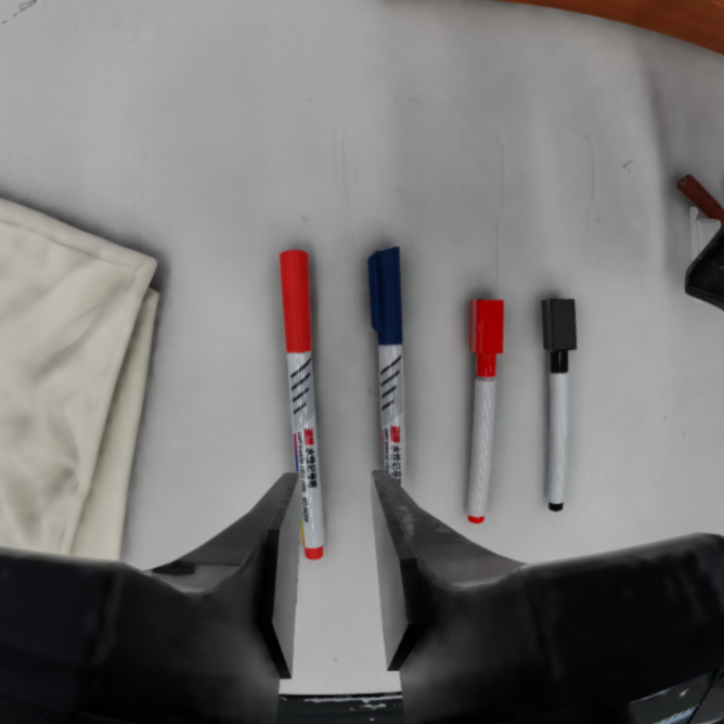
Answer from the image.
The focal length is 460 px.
1. is the blue pen cap at [387, 299] left of the jaws
Return a boolean.
false
2. Which one is less far from the gripper tips: the white marker at [563, 401] or the plain white pen at [482, 470]? Tell me briefly.
I'd say the plain white pen.
3. Is the black pen cap at [558, 337] to your left, gripper-wise? Return a boolean.
false
4. Which way is pixel [231, 308] from the gripper, left or right? Tell me briefly.
Left.
5. Which way is pixel [490, 321] from the fingertips, left or right, and how far, in centimetres? Round it. Tell me briefly.
Roughly 7 cm right.
6. Is pixel [358, 380] on the left or right of the gripper as seen in the photo? Tell me briefly.
Easy: right.
7. Say the depth of the black pen cap at [558, 337]. Measure in centimetres. Round it. Tell me briefly.
The black pen cap at [558, 337] sits about 19 cm away.
